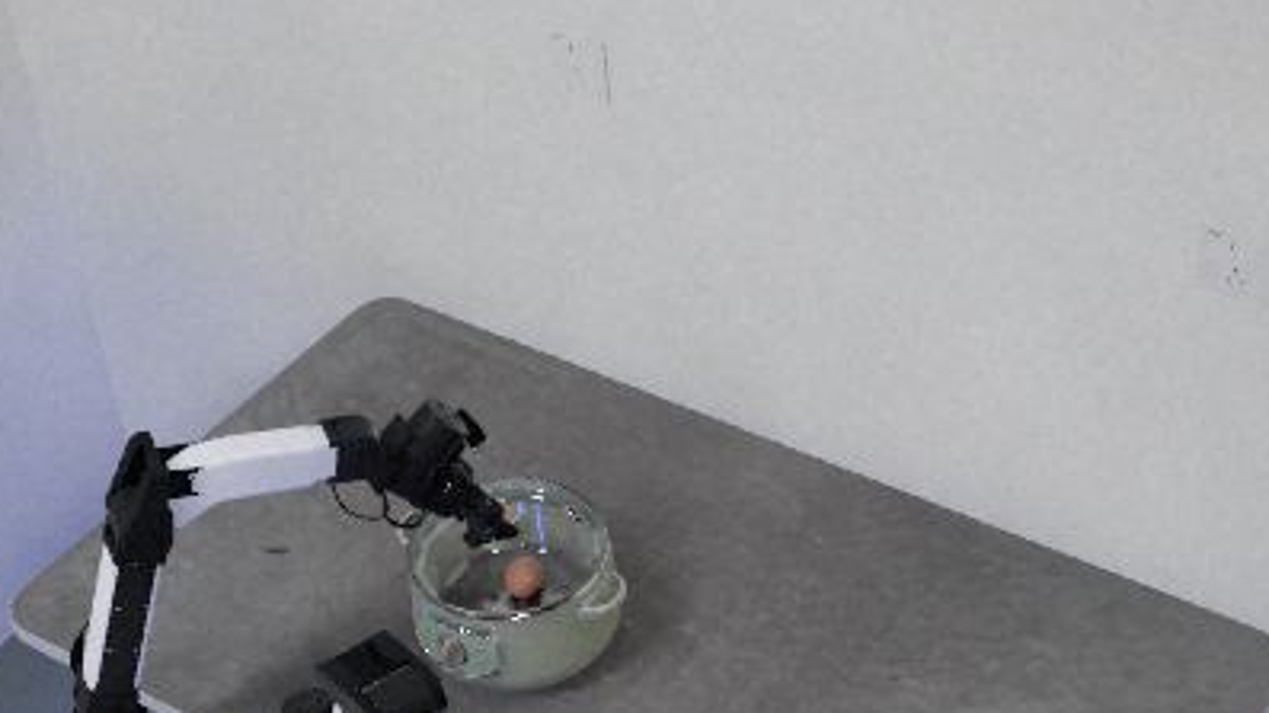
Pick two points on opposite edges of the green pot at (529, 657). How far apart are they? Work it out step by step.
Actual span ≈ 24.1 cm
Edge pixels: (421, 642), (619, 604)
Span in pixels = √((619 - 421)² + (642 - 604)²) = 202 px
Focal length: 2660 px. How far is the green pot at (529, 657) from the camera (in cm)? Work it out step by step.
Distance = focal length · actual span / span in pixels = 2660 · 24.1 / 202 = 317.4 cm
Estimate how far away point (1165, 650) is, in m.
3.04
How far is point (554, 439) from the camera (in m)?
3.48
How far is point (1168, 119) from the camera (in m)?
2.71
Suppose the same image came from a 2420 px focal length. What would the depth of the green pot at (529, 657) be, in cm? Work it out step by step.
Distance = focal length · actual span / span in pixels = 2420 · 24.1 / 202 = 288.7 cm
